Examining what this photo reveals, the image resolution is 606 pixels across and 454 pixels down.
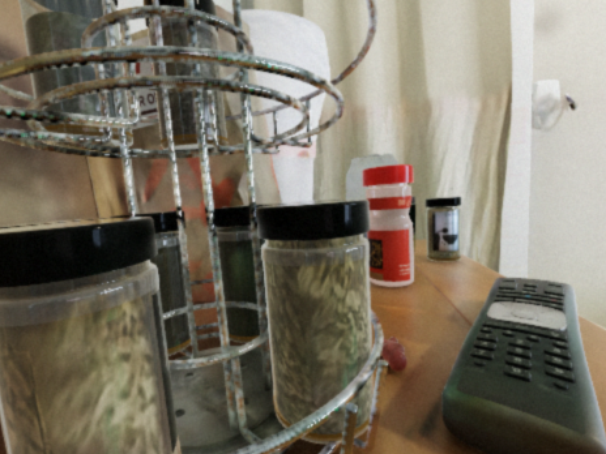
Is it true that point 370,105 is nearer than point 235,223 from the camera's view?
No

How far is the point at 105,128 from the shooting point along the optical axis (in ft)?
0.39

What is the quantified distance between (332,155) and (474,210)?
1.671 feet

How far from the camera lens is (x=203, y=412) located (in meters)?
0.13

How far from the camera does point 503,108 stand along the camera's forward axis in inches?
38.41

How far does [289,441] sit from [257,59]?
98mm

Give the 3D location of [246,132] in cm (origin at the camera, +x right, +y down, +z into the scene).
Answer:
(-2.8, -4.3, 13.3)

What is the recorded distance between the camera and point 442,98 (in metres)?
1.00

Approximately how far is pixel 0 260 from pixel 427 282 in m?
0.36

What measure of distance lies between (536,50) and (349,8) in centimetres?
66.6

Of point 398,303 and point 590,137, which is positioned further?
point 590,137

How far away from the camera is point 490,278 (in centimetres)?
35.1

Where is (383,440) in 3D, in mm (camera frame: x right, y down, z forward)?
(33, 92, 128)

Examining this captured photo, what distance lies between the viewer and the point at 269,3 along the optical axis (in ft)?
3.46

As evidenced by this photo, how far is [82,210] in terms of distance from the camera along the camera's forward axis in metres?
0.24

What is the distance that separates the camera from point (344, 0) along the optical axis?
100.3 centimetres

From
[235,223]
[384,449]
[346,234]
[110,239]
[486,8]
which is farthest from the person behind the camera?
[486,8]

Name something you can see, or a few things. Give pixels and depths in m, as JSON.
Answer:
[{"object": "silver wire stand", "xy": [222, 381], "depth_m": 0.157}, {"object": "dark remote", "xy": [511, 363], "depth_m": 0.139}, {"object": "herb jar", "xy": [446, 242], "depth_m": 0.432}]
